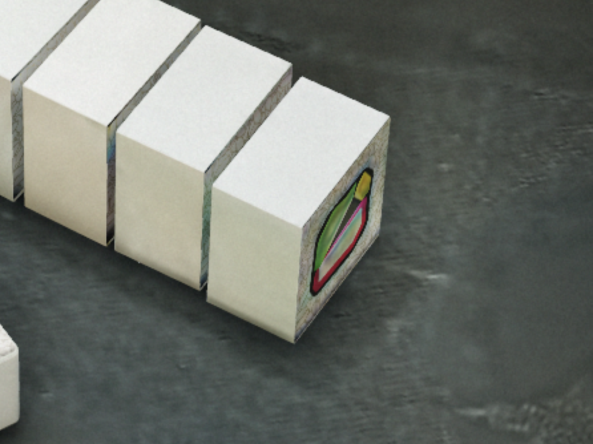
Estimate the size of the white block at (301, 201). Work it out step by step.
Physical size ≈ 5.2 cm
Edge pixels: (219, 308), (373, 109)
Apparent size = √((373 - 219)² + (308 - 109)²) = 252 px
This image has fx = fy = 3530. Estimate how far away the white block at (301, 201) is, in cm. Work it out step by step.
Distance from the camera = focal length · physical size / apparent size = 3530 · 5.2 / 252 = 72.8 cm
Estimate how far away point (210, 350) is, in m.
0.71
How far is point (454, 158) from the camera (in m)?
0.75
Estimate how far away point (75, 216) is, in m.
0.73
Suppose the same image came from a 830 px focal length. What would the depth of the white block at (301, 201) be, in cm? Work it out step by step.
Distance from the camera = focal length · physical size / apparent size = 830 · 5.2 / 252 = 17.1 cm
